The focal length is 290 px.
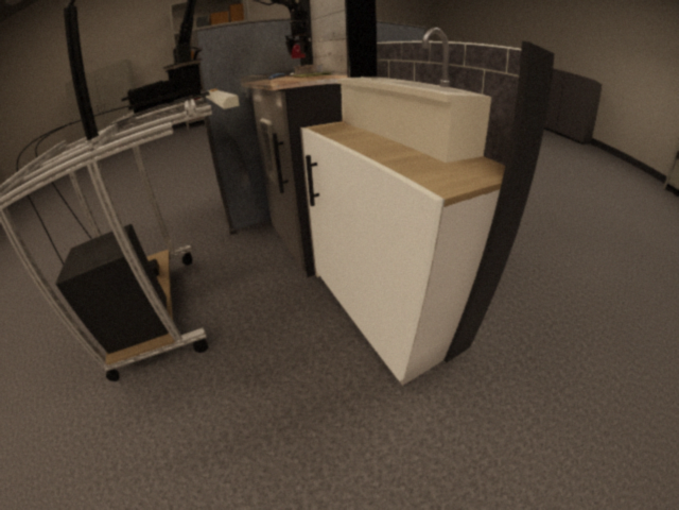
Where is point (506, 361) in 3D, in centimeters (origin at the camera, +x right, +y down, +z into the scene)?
(44.6, 28.4, 66.4)

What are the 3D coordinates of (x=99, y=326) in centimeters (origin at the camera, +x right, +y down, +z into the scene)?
(-59.9, 17.8, 54.8)

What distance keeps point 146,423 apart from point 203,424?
0.537ft

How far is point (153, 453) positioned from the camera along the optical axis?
1.585 feet

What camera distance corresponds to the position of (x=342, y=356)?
2.372ft

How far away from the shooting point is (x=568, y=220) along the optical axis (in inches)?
48.24

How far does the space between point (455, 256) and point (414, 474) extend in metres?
0.446

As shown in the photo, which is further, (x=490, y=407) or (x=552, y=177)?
(x=552, y=177)

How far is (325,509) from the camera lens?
16.61 inches

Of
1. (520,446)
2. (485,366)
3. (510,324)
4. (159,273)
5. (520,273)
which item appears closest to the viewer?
(520,446)

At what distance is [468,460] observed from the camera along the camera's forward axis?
0.478 meters

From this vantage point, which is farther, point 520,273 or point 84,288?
point 520,273

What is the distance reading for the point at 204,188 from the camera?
162.9 centimetres

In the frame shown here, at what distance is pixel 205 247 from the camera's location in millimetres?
1135

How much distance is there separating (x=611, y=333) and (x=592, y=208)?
42.81 inches

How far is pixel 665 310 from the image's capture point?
2.208ft

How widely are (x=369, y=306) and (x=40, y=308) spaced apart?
143.2 centimetres
